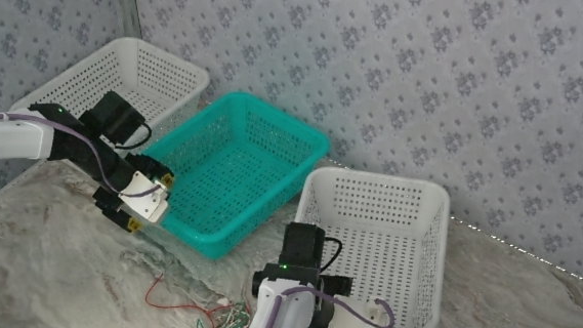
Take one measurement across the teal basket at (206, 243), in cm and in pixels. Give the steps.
Physical size ≈ 25.4 cm
Opposite edges: (190, 119), (271, 214)
Size in pixels = √((271 − 190)² + (214 − 119)²) = 125 px
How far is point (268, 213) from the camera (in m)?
1.43
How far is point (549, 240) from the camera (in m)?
1.39
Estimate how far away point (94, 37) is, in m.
1.59
